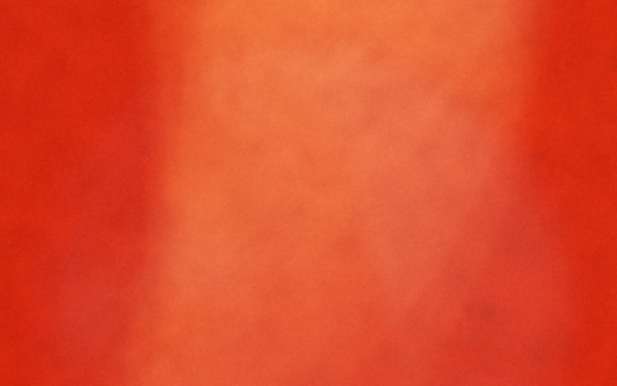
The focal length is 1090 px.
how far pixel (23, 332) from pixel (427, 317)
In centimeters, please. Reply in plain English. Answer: I'd say 4.6 centimeters.
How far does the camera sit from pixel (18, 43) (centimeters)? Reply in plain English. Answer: Roughly 13.8 centimeters.
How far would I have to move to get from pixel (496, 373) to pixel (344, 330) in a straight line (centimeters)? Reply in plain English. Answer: It comes to 1.8 centimeters.
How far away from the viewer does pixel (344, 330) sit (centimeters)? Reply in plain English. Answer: 12.5 centimeters from the camera.
